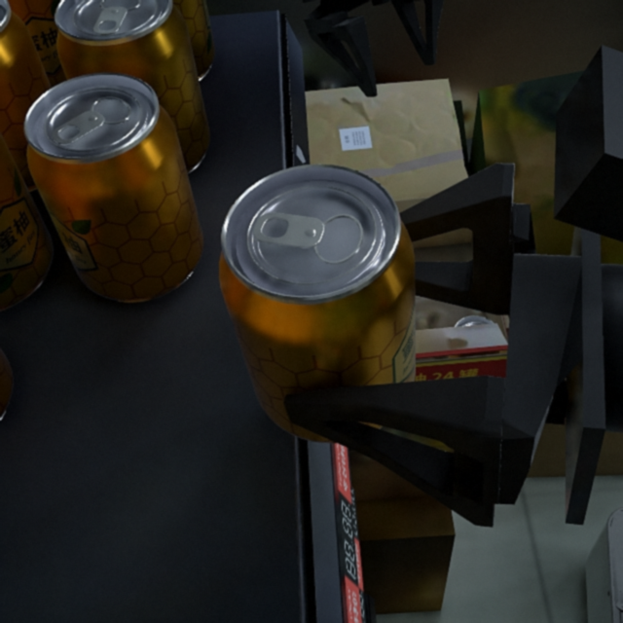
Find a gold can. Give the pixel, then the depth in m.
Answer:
(334, 270), 0.245 m

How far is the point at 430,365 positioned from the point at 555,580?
0.858 m

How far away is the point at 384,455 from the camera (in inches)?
10.78

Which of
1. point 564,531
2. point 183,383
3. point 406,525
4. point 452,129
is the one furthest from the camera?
point 564,531

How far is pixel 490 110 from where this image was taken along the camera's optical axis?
1.749m

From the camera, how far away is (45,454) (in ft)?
1.113

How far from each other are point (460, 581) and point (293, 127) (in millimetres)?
1374

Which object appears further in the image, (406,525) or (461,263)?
(406,525)

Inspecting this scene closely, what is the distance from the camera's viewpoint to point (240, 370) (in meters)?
0.359

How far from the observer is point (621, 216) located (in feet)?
0.646

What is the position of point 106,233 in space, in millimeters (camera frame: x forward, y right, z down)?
(345, -89, -34)

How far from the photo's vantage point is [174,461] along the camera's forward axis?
1.091 feet

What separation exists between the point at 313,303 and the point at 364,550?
3.843 feet

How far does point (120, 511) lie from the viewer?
321 millimetres

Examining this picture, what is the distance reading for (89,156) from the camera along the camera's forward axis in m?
0.318

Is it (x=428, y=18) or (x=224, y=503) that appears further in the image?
(x=428, y=18)

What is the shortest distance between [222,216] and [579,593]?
145.9 centimetres

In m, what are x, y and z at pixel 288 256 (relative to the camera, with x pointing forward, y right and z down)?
(0.250, -0.007, -0.017)
